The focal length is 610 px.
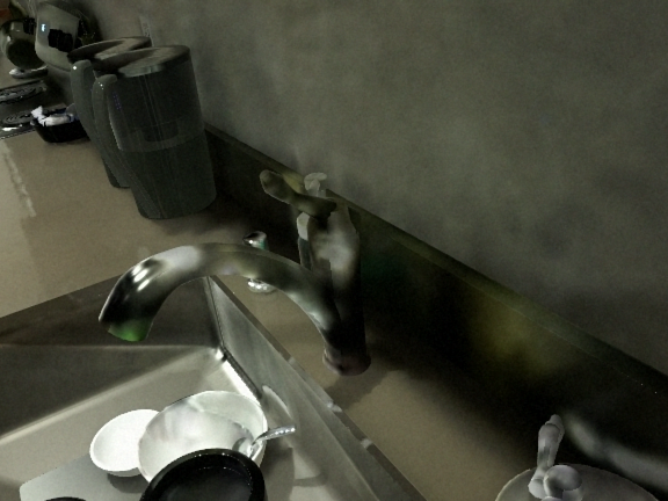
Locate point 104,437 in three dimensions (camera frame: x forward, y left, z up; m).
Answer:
(0.825, 0.315, -0.257)

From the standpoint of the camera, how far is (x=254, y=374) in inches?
34.40

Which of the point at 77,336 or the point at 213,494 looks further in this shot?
the point at 77,336

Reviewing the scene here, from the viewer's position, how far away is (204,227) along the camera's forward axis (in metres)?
0.974

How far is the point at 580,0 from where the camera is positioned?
39.7 centimetres

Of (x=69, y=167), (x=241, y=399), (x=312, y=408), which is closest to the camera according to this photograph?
(x=312, y=408)

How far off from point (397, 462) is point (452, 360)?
0.139 meters

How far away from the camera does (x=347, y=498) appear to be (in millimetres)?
695

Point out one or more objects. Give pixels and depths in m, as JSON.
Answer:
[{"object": "water pitcher", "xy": [173, 187], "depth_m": 0.986}, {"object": "tap lever", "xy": [304, 202], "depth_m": 0.542}]

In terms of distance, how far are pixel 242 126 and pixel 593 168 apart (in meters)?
0.641

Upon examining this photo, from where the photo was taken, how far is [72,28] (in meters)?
1.626

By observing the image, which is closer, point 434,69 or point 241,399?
point 434,69

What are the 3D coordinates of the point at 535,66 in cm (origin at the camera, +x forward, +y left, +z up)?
(44.4, -14.1, 12.9)

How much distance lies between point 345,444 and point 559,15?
0.446m

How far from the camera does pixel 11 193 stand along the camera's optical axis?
121.8 cm

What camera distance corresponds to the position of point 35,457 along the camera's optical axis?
0.837 metres

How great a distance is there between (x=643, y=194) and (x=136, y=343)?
2.430 feet

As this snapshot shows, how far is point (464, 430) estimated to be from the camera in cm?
55.3
